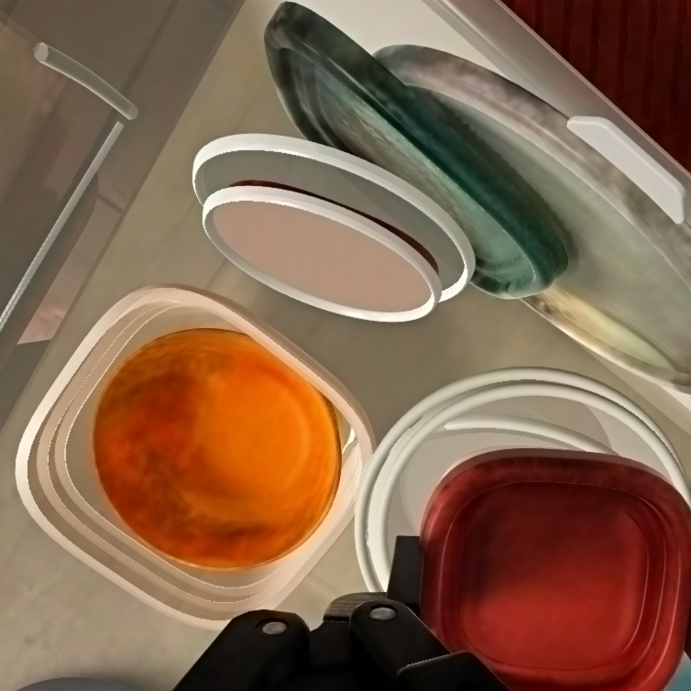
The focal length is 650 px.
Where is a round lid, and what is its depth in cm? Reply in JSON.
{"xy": [389, 280], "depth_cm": 19.7}
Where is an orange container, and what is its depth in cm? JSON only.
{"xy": [161, 435], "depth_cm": 23.0}
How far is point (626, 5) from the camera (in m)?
0.209
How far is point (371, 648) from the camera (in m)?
0.107
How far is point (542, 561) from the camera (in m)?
0.158
